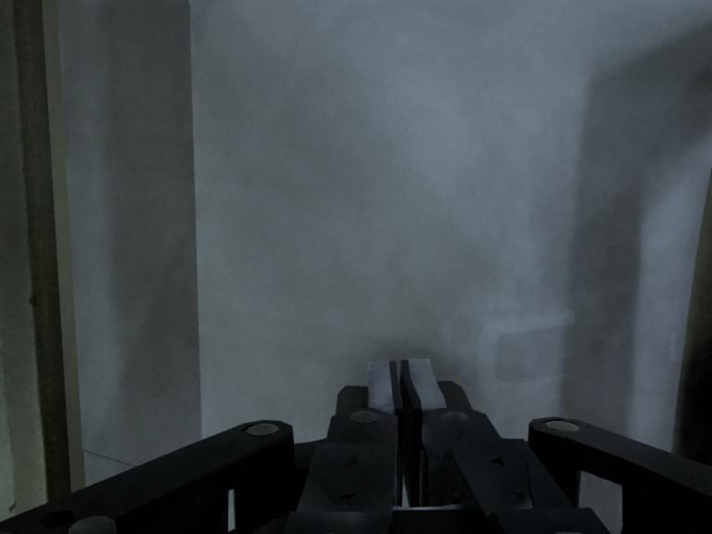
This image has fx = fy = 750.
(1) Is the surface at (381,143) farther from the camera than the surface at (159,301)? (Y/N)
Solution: N.
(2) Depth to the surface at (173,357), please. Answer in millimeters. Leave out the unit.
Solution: 841
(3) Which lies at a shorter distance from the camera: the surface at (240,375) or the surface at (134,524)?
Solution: surface at (134,524)
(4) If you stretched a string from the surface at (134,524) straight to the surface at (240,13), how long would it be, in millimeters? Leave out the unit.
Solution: 156
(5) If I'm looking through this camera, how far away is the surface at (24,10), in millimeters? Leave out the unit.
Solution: 937
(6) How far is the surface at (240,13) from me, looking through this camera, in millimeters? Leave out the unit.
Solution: 216
